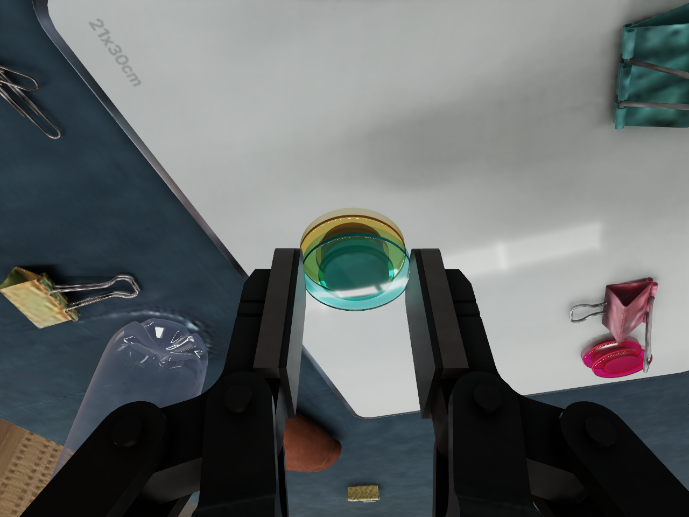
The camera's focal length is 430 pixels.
The pink binder clip at (x=618, y=320) sits 20.9 cm from the camera.
In the photo, the small paper clips at (x=11, y=87) is found to the left of the gripper.
Along the gripper's pointing direction, the yellow binder clip at (x=38, y=295) lies ahead of the fingertips by 5.9 cm.
Measured against the claw, the pink binder clip at (x=618, y=320) lies right.
The left-right offset of the yellow binder clip at (x=38, y=295) with respect to the end effector is 15.0 cm to the left.
